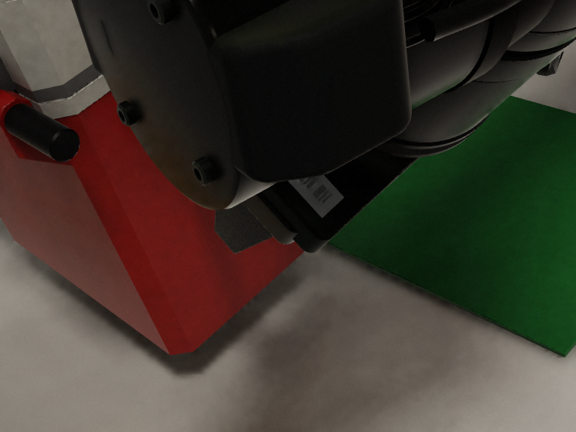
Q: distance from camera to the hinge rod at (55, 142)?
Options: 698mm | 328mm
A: 328mm
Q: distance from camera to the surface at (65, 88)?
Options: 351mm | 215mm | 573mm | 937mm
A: 351mm
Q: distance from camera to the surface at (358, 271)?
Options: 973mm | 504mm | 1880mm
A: 504mm
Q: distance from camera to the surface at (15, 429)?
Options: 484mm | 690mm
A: 484mm
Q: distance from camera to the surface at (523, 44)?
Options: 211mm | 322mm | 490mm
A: 211mm
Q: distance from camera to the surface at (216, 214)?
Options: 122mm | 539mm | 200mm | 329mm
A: 329mm
